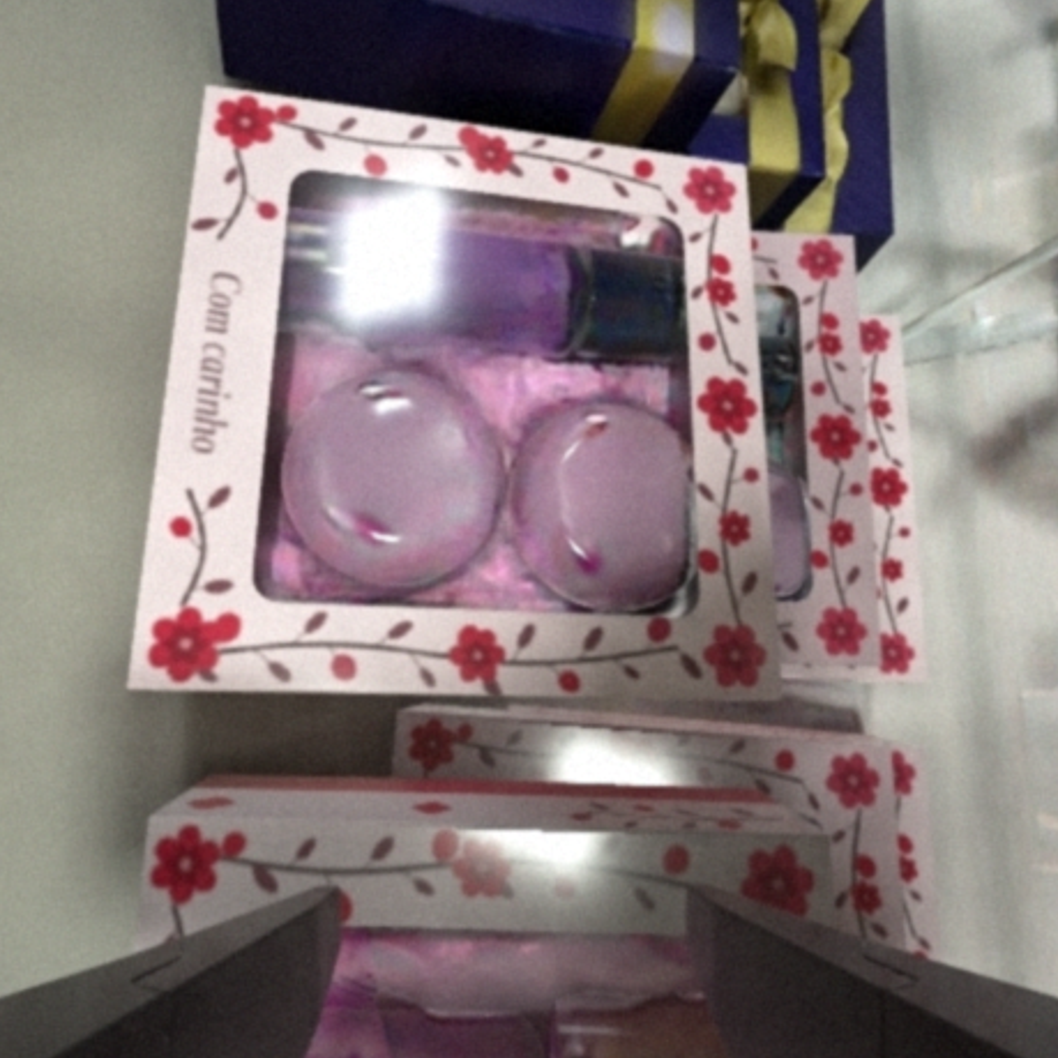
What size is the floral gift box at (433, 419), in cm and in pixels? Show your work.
Real size ≈ 16.5 cm
Edges: (166, 385), (767, 463)
Size in the image = √((767 - 166)² + (463 - 385)²) = 606 px
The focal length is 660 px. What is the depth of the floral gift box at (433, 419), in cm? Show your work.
Distance from the camera = focal length × real size / size in the image = 660 × 16.5 / 606 = 18.0 cm
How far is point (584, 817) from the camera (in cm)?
16.8
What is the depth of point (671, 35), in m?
0.213
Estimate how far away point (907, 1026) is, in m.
0.061
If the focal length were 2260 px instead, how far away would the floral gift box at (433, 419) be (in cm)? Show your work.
Distance from the camera = focal length × real size / size in the image = 2260 × 16.5 / 606 = 61.5 cm
